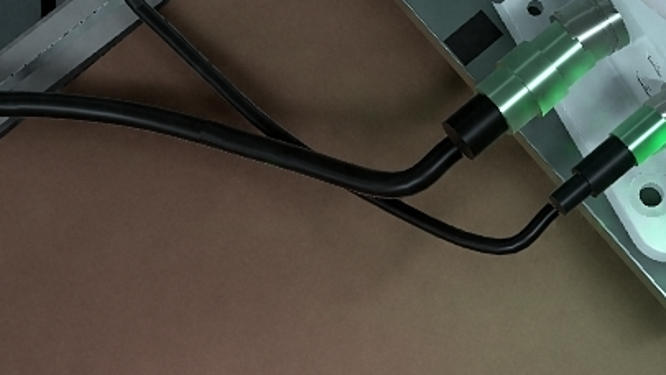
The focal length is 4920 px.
What's the z-distance of the spot at (316, 263) from the camera? [meters] Round it. -> 1.8
Please report the distance between the lens and the spot at (107, 13). [meters] Round it. -> 1.8
Compute the depth of the spot at (259, 347) in camera coordinates. [meters] Round it. -> 1.7
Please report the distance between the lens and the spot at (86, 323). [meters] Round it. -> 1.7
How far from the camera would you say the spot at (625, 94) is? [meters] Round it. -> 1.7
How far does the spot at (142, 326) lie from the point of view of this shot? [meters] Round it. -> 1.7
How far does the camera sit from the spot at (48, 58)? [meters] Round it. -> 1.8
